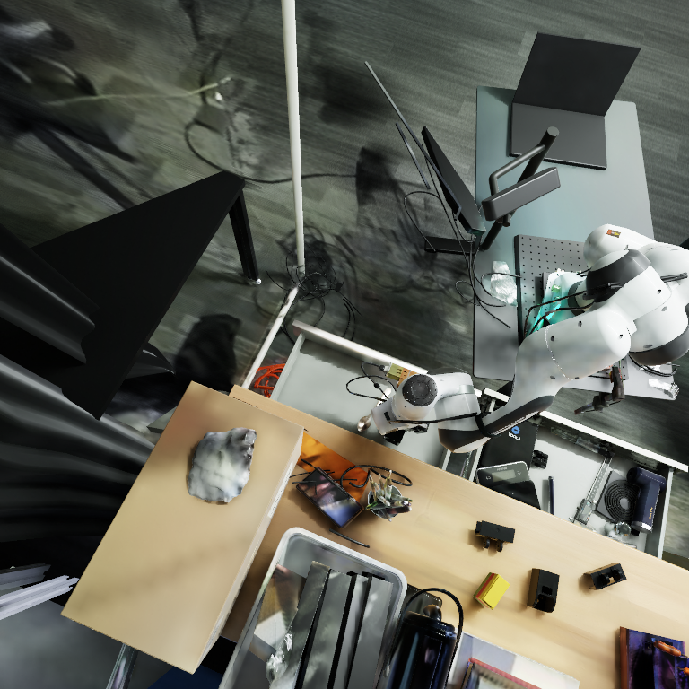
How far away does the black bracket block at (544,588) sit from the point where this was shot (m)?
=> 1.09
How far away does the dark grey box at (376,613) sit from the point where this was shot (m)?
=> 0.91
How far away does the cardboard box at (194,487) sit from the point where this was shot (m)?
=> 0.83
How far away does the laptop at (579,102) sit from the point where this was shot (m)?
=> 1.73
